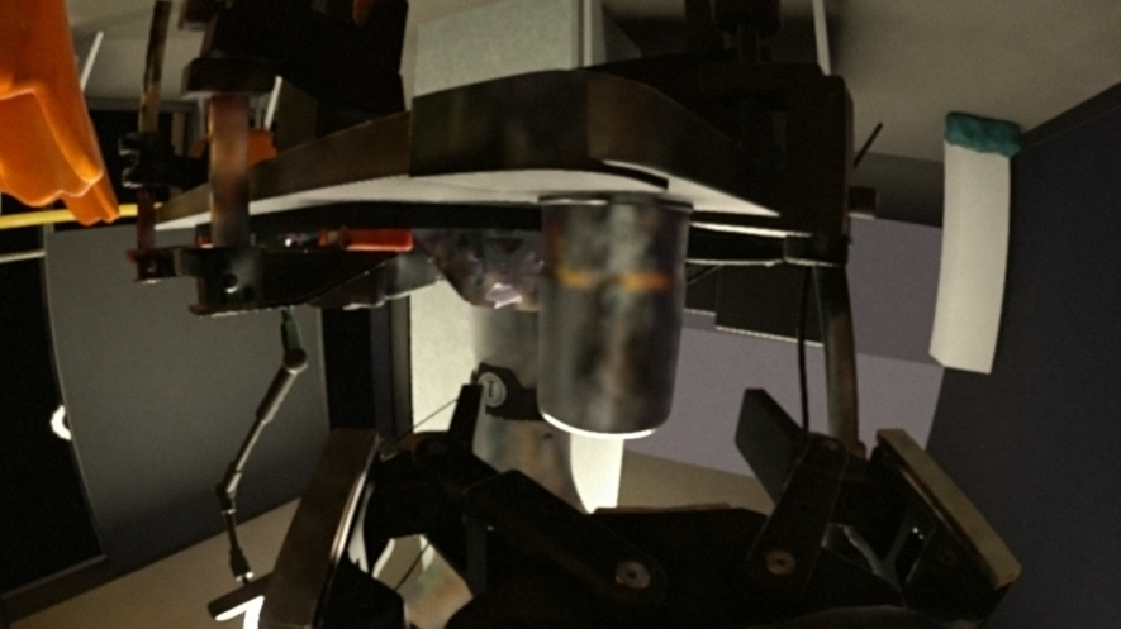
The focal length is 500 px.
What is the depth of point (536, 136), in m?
0.08
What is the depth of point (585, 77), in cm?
7.9
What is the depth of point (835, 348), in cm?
18.3
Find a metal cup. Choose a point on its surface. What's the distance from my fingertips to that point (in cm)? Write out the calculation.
Where the fingertips would meet: pixel (611, 397), depth ≈ 17.1 cm
Metal cup: pixel (592, 251), depth ≈ 15.8 cm
Ahead = object depth - fingertip depth = 15.8 - 17.1 = -1.3 cm
Right of the fingertips ≈ -0.9 cm
Down from the fingertips ≈ -4.8 cm
Total distance = √(ahead² + right² + down²) = √((-1.3)² + (-0.9)² + (-4.8)²) = 5.1 cm
